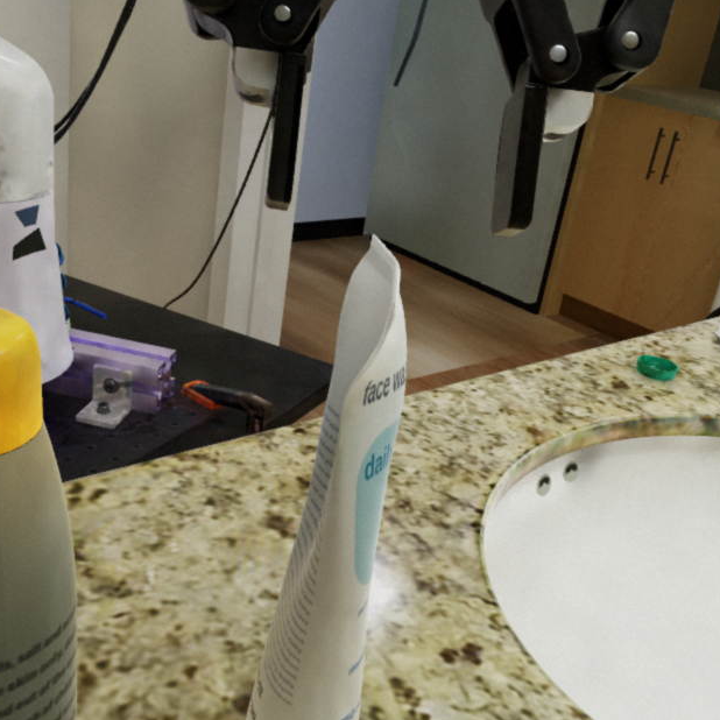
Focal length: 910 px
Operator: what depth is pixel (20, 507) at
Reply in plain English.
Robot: From the viewpoint of this photo, pixel (20, 507) is 173 mm away.
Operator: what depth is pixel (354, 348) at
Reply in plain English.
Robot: From the viewpoint of this photo, pixel (354, 348) is 270 mm away.
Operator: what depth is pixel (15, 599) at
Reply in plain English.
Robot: From the viewpoint of this photo, pixel (15, 599) is 177 mm away.
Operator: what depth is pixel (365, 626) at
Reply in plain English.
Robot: From the viewpoint of this photo, pixel (365, 626) is 277 mm away.
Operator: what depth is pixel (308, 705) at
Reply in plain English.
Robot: From the viewpoint of this photo, pixel (308, 705) is 272 mm away.
